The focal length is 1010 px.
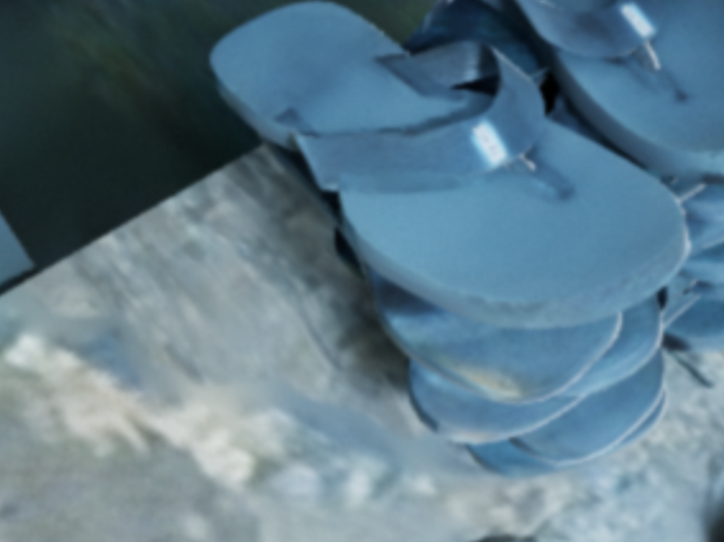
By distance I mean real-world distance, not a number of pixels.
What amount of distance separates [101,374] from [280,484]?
0.136 meters

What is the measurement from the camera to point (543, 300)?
394 mm

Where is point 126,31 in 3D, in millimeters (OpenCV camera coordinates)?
(-406, -415, 1771)

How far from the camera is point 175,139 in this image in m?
1.625

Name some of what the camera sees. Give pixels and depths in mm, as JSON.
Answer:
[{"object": "dark strap flip flop", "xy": [525, 216], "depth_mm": 431}]

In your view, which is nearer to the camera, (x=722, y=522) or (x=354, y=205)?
(x=354, y=205)

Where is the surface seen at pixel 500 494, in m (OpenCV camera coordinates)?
(0.078, 0.125, 0.575)

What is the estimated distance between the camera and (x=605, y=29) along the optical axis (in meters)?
0.483

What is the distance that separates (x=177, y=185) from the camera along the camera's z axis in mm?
1573

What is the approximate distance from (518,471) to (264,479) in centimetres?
14.8

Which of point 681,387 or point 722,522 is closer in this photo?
point 722,522

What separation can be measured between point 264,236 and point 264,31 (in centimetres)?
17.2

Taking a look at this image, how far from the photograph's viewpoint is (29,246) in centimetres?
153.4

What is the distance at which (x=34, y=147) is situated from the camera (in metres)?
1.641

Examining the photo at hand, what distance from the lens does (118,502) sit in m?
0.597

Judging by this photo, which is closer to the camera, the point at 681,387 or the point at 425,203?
the point at 425,203

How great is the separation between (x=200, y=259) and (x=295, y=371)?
108mm

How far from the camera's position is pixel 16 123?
5.486ft
